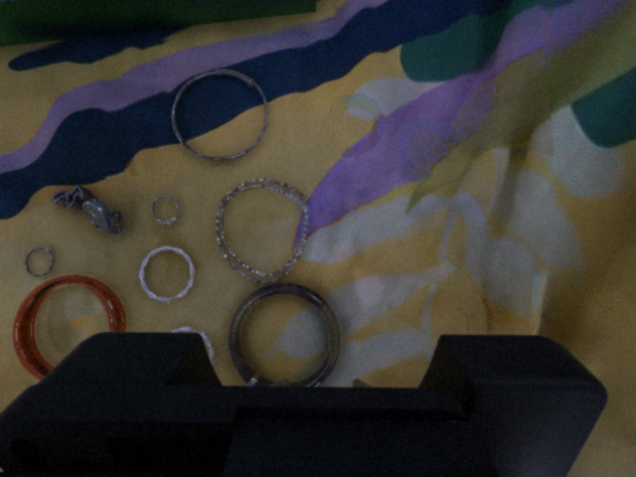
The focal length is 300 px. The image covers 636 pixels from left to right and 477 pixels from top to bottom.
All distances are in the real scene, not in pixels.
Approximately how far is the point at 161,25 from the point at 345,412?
0.280 m

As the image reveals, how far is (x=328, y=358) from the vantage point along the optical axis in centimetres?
19.2

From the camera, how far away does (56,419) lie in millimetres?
35

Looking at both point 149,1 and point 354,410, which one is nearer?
point 354,410

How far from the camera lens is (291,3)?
209 millimetres

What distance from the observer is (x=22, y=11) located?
0.643ft

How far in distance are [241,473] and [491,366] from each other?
3.6 cm

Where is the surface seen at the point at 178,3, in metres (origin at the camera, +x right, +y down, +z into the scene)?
(-0.095, -0.160, 0.201)

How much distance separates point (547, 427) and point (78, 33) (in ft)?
1.071

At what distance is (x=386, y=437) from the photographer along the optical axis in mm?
34

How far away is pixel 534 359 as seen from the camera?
4.4 cm

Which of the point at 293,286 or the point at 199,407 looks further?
the point at 293,286

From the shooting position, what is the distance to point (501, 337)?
0.049m

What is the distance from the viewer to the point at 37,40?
220 mm

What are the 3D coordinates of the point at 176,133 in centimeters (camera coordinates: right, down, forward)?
(-10.1, -7.5, 21.0)

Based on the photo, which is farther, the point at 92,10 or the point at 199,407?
the point at 92,10

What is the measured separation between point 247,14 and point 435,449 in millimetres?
268
